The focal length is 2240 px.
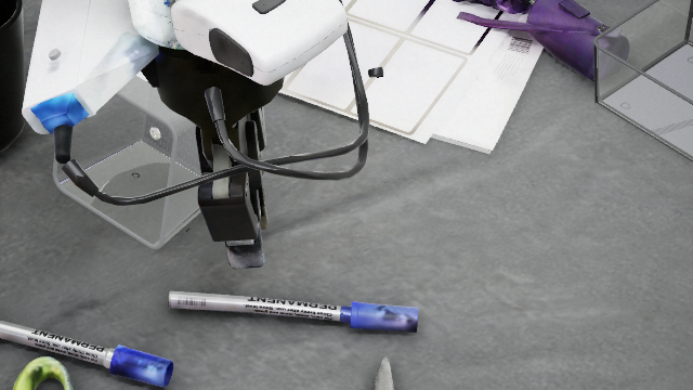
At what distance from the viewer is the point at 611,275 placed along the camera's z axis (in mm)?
1490

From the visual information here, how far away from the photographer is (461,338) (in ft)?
4.71

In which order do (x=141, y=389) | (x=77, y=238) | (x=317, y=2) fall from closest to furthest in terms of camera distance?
(x=317, y=2), (x=141, y=389), (x=77, y=238)

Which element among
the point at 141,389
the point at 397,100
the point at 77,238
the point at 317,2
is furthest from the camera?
the point at 397,100

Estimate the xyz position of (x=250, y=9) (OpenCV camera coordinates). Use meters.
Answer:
(-0.052, -0.101, 1.215)

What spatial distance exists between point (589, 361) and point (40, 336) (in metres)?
0.35

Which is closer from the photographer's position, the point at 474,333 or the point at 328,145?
the point at 474,333

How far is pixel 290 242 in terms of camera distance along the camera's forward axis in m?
1.49

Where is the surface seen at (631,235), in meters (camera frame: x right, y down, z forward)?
(0.194, 0.028, 1.521)

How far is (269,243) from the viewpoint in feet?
4.87

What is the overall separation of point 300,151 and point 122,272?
0.17 meters

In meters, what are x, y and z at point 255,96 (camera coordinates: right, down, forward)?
(-0.052, -0.056, 1.278)

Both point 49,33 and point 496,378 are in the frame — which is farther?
point 496,378

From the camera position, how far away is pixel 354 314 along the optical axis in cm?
142.6

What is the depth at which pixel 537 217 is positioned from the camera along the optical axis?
152.9cm

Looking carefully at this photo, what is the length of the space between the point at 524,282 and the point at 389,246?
0.307 ft

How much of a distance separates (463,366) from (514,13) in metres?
0.37

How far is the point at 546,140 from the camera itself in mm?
1589

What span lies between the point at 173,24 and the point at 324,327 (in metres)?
0.28

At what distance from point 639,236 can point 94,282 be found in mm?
370

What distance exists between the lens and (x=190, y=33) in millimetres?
1225

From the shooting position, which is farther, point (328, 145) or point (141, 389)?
point (328, 145)

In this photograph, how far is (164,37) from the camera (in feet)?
4.07
